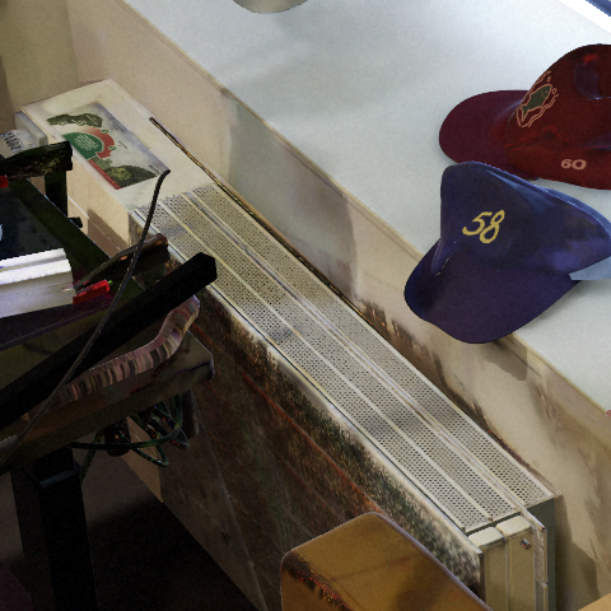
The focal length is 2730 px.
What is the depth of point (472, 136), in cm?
301.8
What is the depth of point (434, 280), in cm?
280.1
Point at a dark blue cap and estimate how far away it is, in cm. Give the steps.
Pixel: (495, 228)
Edge pixels: (492, 340), (543, 187)
Size in the image = √((543 − 492)² + (340 − 187)²) = 161 px
True size ≈ 17.0 cm
Depth = focal length × true size / size in the image = 2730 × 17.0 / 161 = 288.3 cm
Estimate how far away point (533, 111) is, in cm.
299.3
